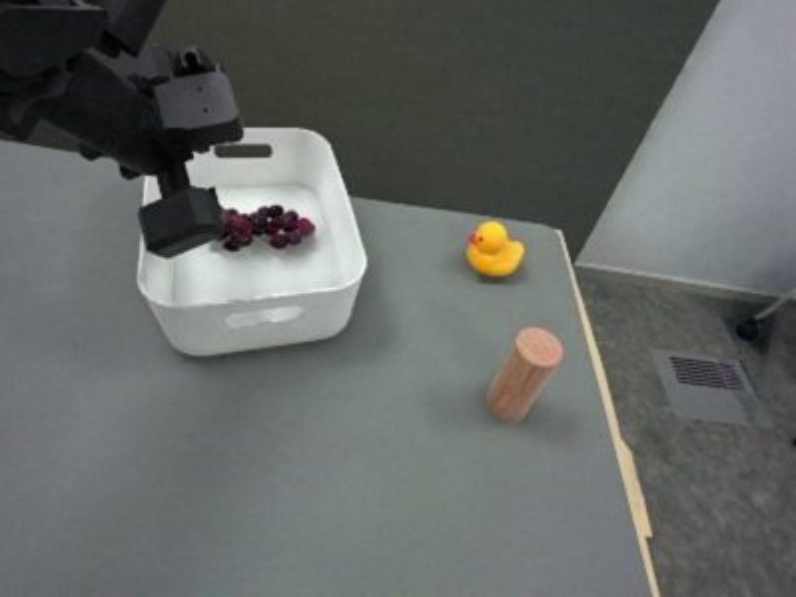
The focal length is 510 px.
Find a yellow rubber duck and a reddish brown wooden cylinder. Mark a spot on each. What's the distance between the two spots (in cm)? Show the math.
Yellow rubber duck: pixel (503, 254), depth ≈ 65.3 cm
Reddish brown wooden cylinder: pixel (529, 346), depth ≈ 46.1 cm
Difference across the image ≈ 9.3 cm
Depth difference = 65.3 - 46.1 = 19.2 cm
Straight-line distance = sqrt(difference across the image^2 + depth difference^2) = sqrt(9.3^2 + 19.2^2) = 21.3 cm
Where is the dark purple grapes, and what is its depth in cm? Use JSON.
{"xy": [254, 226], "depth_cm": 59.5}
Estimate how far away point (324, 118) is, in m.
1.379
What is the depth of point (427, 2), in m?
1.167
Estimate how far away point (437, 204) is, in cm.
157.6
